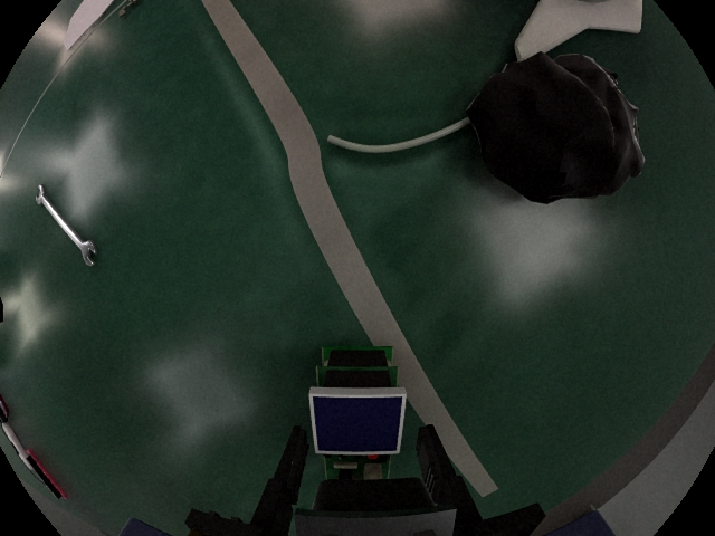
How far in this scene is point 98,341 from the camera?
0.132 m

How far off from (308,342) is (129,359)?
13.3 cm

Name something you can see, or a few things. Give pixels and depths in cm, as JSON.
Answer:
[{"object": "black crumpled cloth", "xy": [530, 147], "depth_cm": 8.9}, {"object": "electronic module", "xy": [346, 382], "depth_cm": 9.8}, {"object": "silver wrench", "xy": [58, 217], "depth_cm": 11.2}]

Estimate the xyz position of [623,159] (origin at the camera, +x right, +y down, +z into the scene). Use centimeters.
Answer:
(12.3, -5.0, 7.7)

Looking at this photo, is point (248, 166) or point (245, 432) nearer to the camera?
point (248, 166)

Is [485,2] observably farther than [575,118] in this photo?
Yes

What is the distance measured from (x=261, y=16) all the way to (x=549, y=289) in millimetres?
219

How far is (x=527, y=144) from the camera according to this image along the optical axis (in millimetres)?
88

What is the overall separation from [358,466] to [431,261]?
0.364 feet

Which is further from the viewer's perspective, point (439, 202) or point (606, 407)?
point (606, 407)

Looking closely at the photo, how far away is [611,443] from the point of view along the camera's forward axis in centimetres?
15.2

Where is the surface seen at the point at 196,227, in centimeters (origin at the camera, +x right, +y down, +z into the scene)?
(-8.0, -2.0, 11.9)

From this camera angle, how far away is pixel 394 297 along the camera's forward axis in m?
0.125

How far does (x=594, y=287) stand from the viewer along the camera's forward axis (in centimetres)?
12.5

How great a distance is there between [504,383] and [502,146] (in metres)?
0.125

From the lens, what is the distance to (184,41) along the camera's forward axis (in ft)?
0.330

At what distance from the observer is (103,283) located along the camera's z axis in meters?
0.124

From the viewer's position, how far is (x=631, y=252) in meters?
0.121
